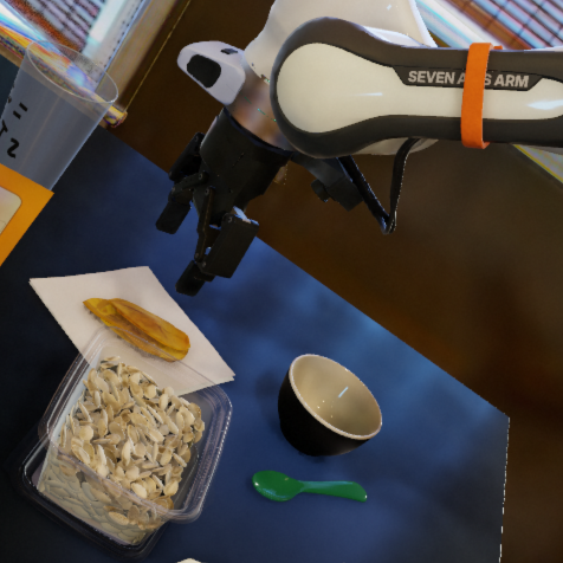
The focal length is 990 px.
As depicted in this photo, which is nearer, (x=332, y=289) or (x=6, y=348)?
(x=6, y=348)

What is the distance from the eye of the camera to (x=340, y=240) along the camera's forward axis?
1945 millimetres

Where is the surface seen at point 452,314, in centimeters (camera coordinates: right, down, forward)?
(34.0, 6.4, 195.0)

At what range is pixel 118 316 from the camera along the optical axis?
1000 mm

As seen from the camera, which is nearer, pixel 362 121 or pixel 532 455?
pixel 362 121

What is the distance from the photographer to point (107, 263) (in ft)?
3.54

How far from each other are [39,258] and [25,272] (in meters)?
0.03

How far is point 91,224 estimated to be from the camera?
1.12m

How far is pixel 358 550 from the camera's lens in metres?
0.95

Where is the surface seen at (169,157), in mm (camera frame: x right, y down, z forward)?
(-218, -242, 1963)

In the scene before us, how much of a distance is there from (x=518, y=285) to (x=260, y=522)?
1122 mm

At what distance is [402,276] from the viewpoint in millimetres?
1943

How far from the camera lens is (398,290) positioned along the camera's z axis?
6.423 feet

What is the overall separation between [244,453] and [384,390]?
0.29m

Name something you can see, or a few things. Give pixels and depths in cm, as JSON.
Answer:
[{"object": "translucent tumbler", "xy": [46, 84], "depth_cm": 92.4}, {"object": "small bowl", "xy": [327, 399], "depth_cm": 106.4}]

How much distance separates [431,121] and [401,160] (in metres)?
0.08

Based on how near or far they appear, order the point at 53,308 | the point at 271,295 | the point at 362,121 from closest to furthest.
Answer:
1. the point at 362,121
2. the point at 53,308
3. the point at 271,295

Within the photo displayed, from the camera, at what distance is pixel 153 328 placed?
3.290ft
